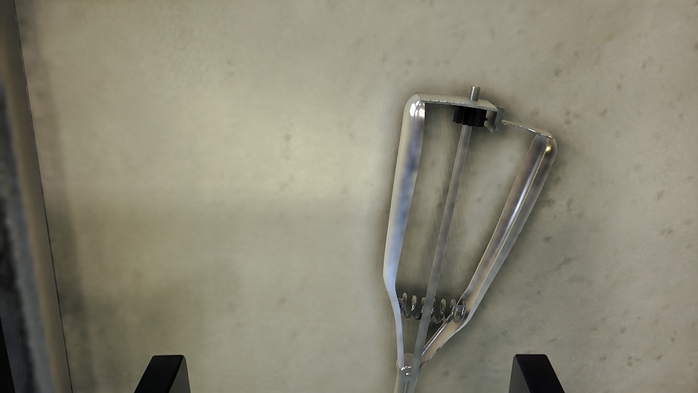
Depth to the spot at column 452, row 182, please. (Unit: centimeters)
23.1 centimeters, roughly.
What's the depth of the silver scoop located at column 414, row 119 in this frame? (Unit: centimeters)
That's 21.5 centimeters.
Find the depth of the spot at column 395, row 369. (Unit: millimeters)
That's 280 millimeters.
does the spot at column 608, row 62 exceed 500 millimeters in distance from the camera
no
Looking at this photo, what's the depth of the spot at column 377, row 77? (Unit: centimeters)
The camera is 22.3 centimeters from the spot at column 377, row 77.
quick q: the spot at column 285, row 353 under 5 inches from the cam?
no
